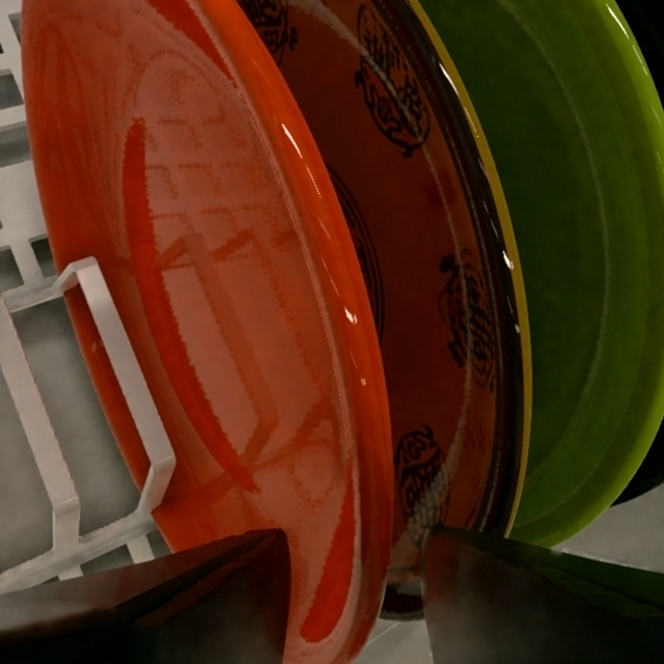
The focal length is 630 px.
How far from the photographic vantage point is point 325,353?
0.106 m

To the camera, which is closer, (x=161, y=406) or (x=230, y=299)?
(x=230, y=299)

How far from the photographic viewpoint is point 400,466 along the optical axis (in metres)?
0.137

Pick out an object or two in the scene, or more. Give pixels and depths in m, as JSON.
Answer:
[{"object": "white dish rack", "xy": [27, 396], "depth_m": 0.151}]

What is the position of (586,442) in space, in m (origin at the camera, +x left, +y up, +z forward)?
(-0.047, -0.020, 0.116)

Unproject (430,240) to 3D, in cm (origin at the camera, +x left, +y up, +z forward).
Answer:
(-1.7, 1.6, 10.8)

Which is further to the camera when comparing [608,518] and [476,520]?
[608,518]

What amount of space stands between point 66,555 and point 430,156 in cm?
15.2

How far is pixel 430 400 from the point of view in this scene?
122mm

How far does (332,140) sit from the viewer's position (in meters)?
0.123

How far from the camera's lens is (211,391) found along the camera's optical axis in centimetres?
15.8

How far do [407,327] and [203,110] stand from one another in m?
0.055

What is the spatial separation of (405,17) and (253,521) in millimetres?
119

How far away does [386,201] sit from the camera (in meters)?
0.115

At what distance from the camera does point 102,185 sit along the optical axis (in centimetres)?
17.2

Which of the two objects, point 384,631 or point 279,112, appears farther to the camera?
point 384,631

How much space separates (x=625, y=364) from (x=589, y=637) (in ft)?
0.254

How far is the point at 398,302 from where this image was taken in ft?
0.395
